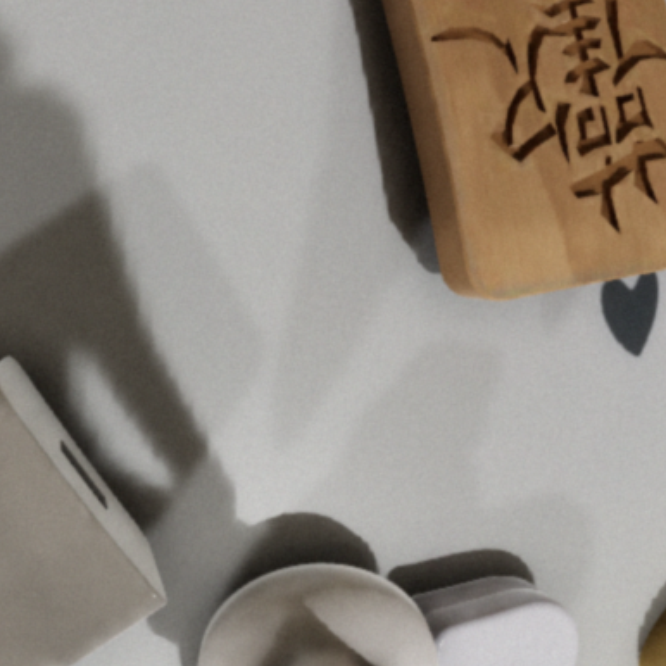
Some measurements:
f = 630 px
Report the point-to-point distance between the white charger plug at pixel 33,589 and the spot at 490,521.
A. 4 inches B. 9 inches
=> A
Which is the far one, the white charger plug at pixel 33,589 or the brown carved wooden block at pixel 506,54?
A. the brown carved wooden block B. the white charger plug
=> A
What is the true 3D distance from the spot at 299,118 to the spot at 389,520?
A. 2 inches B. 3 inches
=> B
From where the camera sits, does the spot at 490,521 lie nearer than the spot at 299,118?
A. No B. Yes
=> A
